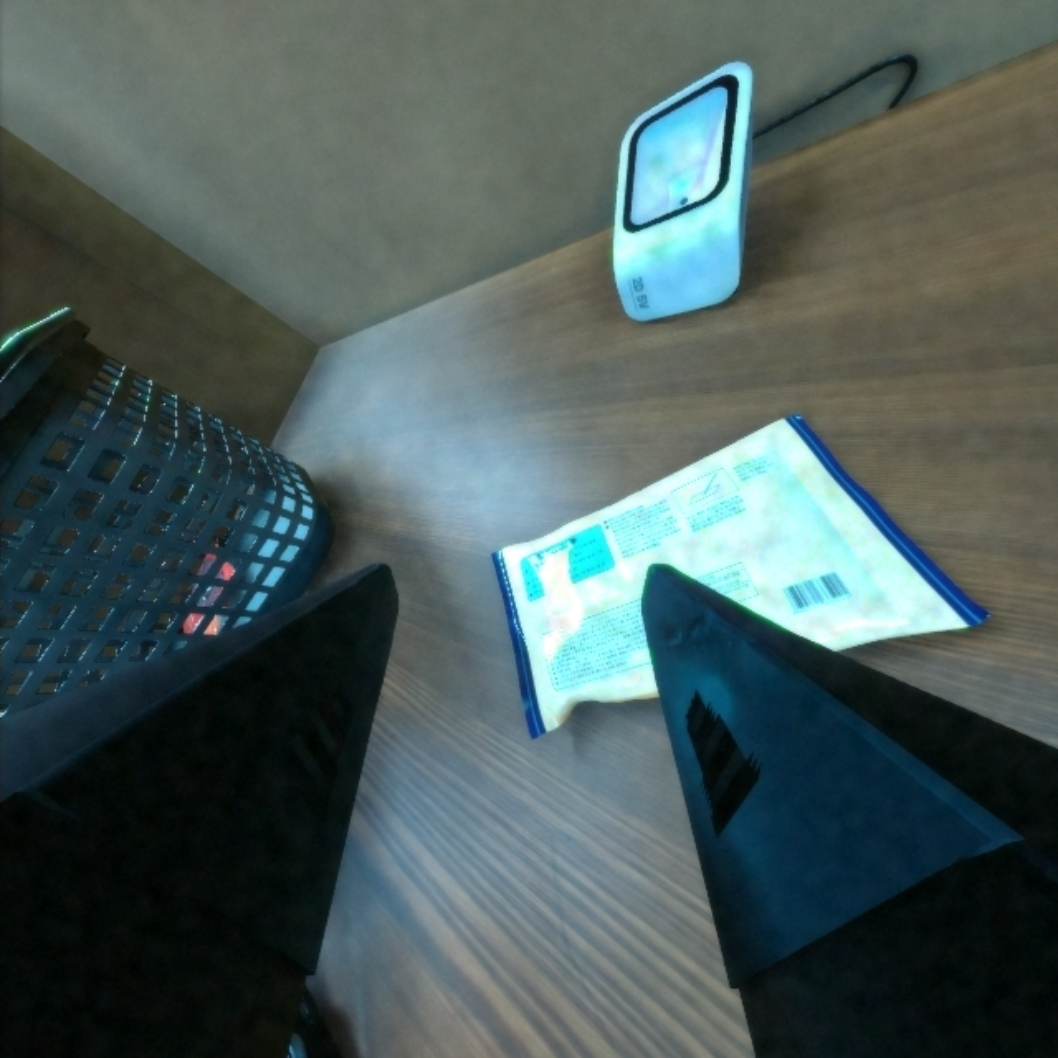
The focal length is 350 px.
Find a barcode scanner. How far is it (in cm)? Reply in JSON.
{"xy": [693, 181], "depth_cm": 27.6}
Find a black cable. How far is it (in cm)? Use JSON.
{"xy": [901, 58], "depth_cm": 23.5}
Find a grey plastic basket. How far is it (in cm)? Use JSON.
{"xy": [37, 387], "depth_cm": 25.3}
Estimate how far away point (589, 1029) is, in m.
0.18
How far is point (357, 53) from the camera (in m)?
0.31
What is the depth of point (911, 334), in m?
0.21
